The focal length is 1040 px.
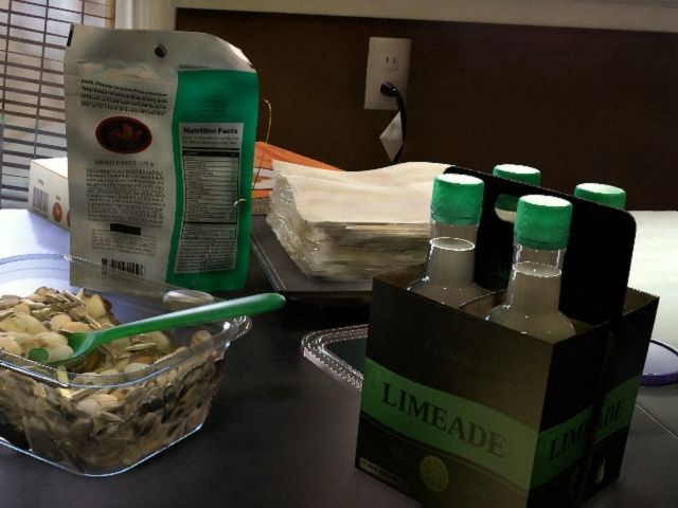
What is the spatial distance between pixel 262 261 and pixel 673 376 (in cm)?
31.1

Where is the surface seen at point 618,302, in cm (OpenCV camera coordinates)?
(13.4, 2.3, 49.8)

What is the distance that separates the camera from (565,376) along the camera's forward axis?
48.2 cm

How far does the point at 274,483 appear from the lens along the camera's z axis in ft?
1.805

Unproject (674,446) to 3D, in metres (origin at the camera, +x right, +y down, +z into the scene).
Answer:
(0.203, 0.116, 0.629)

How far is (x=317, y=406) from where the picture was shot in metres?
0.645

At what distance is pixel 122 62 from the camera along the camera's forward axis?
752mm

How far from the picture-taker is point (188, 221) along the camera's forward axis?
31.22 inches

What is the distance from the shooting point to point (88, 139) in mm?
773

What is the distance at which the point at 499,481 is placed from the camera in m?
0.499

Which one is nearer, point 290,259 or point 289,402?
point 289,402

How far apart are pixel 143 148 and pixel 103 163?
0.107ft

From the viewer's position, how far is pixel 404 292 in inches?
20.52

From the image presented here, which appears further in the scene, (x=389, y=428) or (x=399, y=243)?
(x=399, y=243)

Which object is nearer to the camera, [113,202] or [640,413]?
[640,413]

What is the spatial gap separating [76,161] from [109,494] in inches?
12.95

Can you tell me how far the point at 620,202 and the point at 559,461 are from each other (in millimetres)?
132
